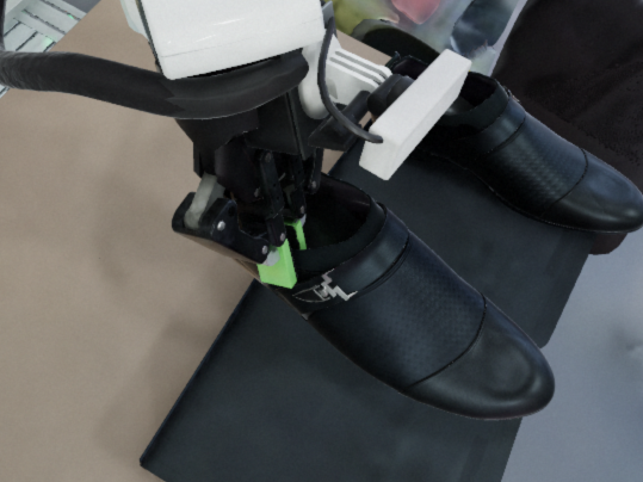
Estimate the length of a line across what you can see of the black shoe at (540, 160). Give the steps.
True span ≈ 8.1 cm
Edges: (515, 211), (555, 133)
Span in pixels = √((555 − 515)² + (211 − 133)²) = 88 px
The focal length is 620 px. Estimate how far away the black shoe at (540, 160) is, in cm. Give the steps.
Depth = focal length × true span / span in pixels = 620 × 8.1 / 88 = 57.1 cm
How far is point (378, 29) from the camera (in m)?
1.428
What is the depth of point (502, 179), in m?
0.562
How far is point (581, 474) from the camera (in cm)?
144.7
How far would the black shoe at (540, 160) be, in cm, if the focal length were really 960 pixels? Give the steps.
Depth = focal length × true span / span in pixels = 960 × 8.1 / 88 = 88.4 cm
